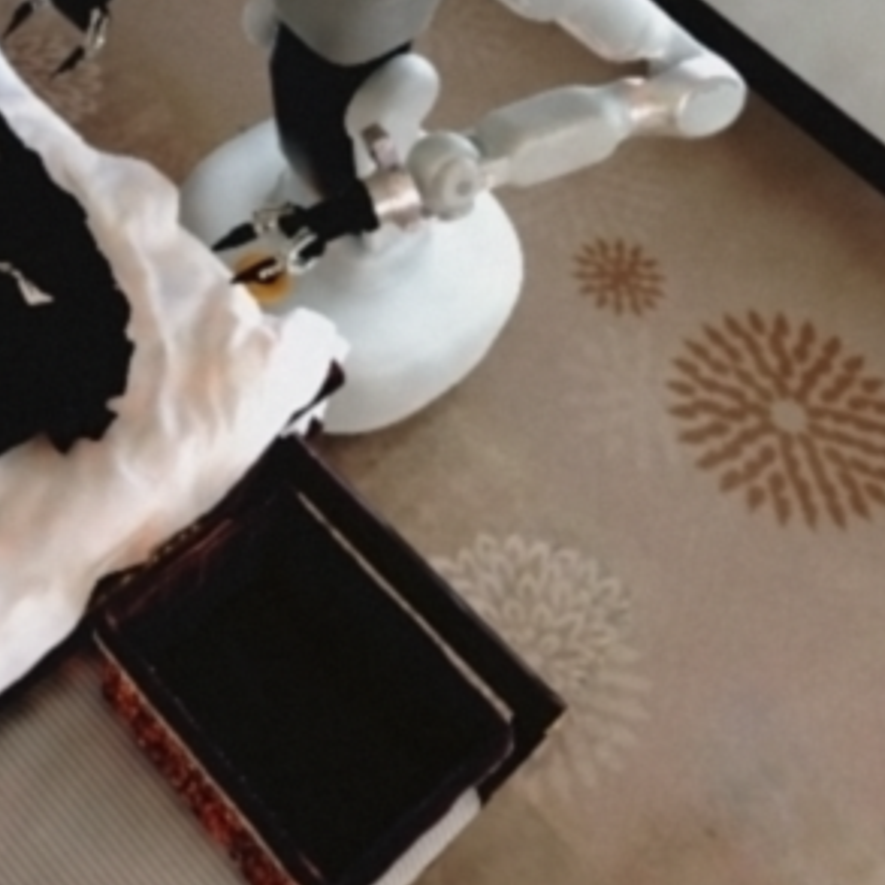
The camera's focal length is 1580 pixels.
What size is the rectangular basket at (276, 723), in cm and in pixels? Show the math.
Actual span ≈ 42.2 cm
Edge pixels: (160, 559), (414, 842)
Span in pixels = sqrt((414 - 160)^2 + (842 - 559)^2) = 380 px
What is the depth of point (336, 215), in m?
1.89
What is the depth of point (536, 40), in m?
3.41
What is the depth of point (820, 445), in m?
2.92
